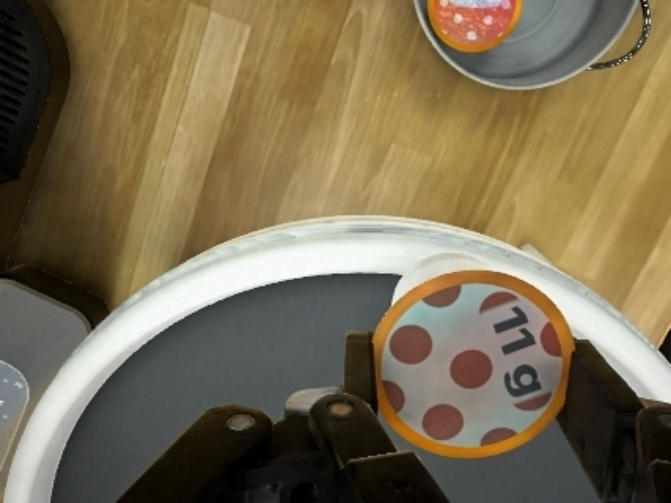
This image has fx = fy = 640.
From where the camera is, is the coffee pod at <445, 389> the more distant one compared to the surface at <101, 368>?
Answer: no
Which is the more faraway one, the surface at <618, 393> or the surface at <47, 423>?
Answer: the surface at <47, 423>
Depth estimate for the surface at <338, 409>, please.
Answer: 121mm
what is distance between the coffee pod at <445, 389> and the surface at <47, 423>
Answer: 166mm
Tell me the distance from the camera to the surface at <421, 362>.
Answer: 156mm
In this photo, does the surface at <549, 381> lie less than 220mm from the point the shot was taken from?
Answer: yes
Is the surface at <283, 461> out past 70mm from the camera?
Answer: yes
